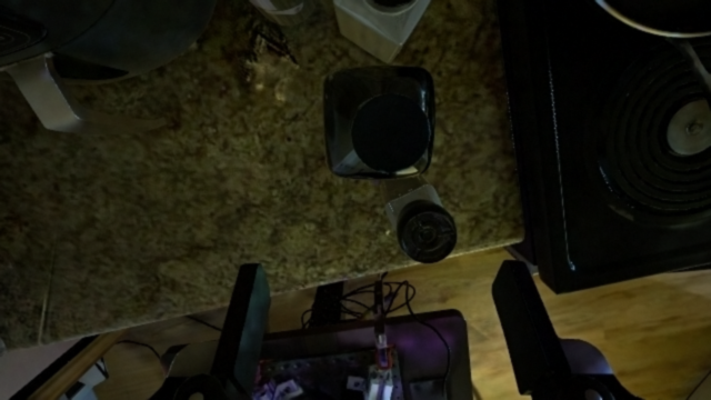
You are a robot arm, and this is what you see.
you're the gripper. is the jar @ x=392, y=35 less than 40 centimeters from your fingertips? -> yep
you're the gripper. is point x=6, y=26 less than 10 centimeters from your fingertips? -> nope
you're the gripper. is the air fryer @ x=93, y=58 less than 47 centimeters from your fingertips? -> yep
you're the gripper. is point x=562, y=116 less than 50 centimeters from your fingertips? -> yep
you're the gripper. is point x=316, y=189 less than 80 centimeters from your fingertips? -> yep
